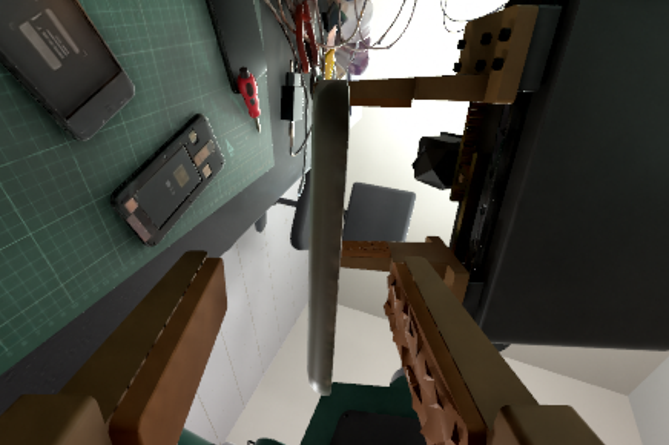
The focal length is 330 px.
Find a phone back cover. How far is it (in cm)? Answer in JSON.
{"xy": [329, 145], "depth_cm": 5.6}
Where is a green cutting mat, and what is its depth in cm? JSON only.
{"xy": [34, 198], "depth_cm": 23.7}
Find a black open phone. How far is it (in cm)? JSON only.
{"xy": [141, 224], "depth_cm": 31.6}
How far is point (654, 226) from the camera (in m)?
0.122
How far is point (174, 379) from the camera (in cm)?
4.2
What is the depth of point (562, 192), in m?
0.117
